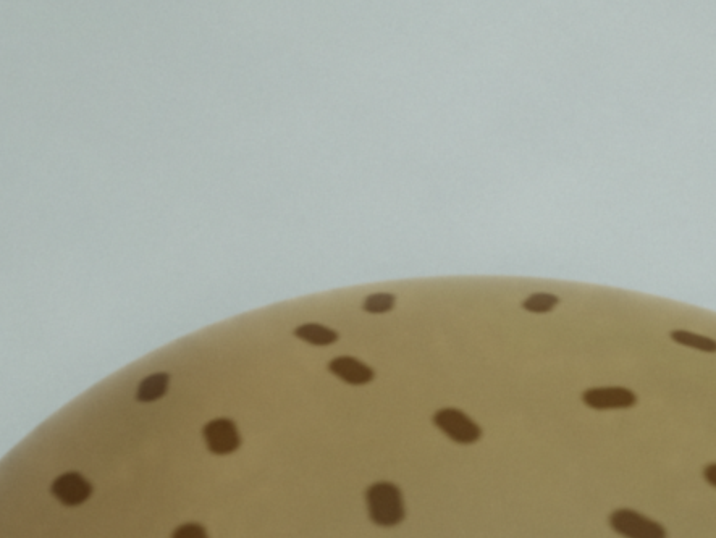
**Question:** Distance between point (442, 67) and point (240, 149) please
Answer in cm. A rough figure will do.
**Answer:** 2 centimeters.

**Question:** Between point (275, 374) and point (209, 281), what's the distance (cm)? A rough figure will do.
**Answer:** 8 centimeters.

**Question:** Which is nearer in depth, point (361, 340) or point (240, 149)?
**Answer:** Point (361, 340).

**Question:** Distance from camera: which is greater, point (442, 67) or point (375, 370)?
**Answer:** Point (442, 67).

